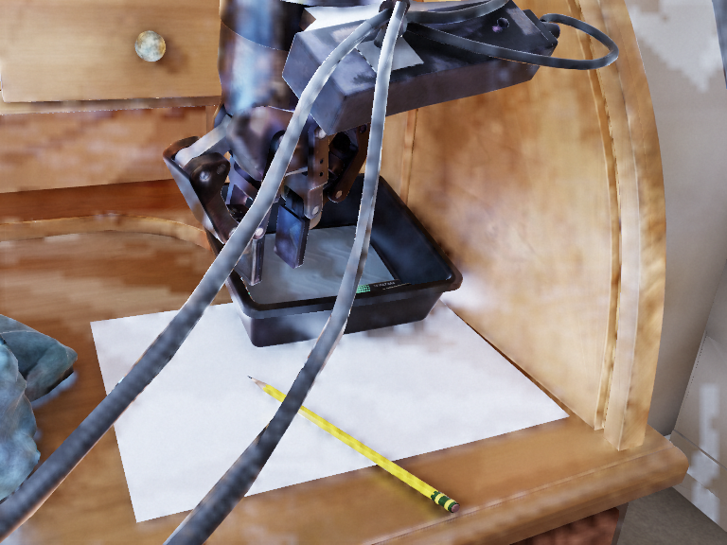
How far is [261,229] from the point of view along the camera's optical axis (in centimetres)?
42.2

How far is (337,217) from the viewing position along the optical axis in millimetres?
690

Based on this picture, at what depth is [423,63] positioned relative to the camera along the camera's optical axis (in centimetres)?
30.3

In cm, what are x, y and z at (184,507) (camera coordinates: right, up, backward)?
(-9.5, -12.5, -39.7)

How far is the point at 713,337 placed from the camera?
1.460m

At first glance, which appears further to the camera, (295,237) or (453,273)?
(453,273)

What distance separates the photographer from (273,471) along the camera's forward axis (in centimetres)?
42.7

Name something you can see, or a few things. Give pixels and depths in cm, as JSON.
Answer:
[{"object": "pencil", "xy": [386, 463], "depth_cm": 43.2}]

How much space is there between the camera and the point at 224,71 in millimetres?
365

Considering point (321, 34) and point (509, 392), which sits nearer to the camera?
point (321, 34)

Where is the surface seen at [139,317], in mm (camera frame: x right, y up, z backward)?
(-170, -34, -570)

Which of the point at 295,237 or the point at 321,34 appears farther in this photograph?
the point at 295,237

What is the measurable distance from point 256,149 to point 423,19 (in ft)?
0.414

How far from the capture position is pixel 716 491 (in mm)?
1496

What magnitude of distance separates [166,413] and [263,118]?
0.203 metres

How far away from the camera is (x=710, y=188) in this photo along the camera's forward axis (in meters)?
1.333

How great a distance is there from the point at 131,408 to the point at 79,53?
257 millimetres

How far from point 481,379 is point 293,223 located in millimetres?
179
